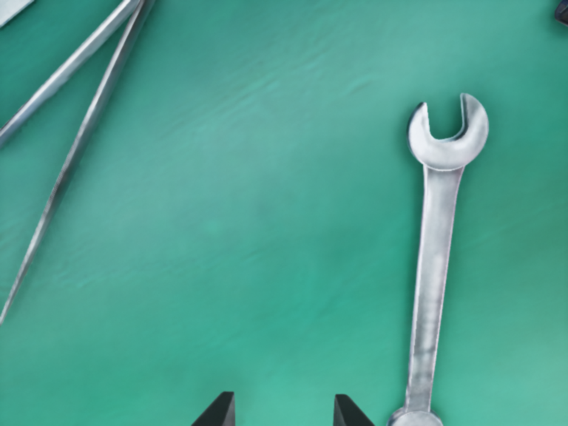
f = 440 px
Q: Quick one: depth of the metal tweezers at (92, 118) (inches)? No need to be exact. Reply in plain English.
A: From the lens, the metal tweezers at (92, 118) is about 5 in away.
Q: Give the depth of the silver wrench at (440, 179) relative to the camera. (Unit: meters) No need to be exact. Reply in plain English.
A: The estimated depth of the silver wrench at (440, 179) from the camera is 0.13 m.
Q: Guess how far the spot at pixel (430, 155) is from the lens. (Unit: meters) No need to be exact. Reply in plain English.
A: The spot at pixel (430, 155) lies at roughly 0.13 m from the camera.
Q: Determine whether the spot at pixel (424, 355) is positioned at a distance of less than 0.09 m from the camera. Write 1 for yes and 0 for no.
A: 0
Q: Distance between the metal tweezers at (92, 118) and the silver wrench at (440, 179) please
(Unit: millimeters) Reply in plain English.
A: A string stretched from the metal tweezers at (92, 118) to the silver wrench at (440, 179) would measure 99 mm.
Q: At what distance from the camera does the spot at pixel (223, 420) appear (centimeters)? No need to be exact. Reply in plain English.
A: Seen from the camera, the spot at pixel (223, 420) lies at a depth of 9 cm.
